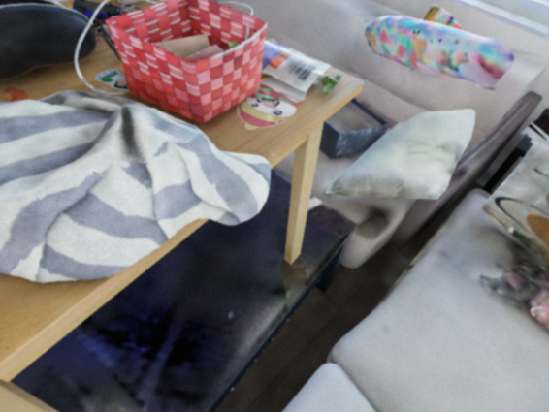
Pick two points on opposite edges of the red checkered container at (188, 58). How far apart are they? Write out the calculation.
Actual size ≈ 17.4 cm
Edges: (126, 80), (265, 33)
Size in pixels = √((265 - 126)² + (80 - 33)²) = 147 px
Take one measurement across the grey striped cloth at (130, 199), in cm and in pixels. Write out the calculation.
Actual size ≈ 13.2 cm
Edges: (130, 100), (130, 265)
Size in pixels = 265 - 100 = 165 px
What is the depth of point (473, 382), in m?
0.717
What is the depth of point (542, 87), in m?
1.383
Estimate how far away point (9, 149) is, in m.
0.243
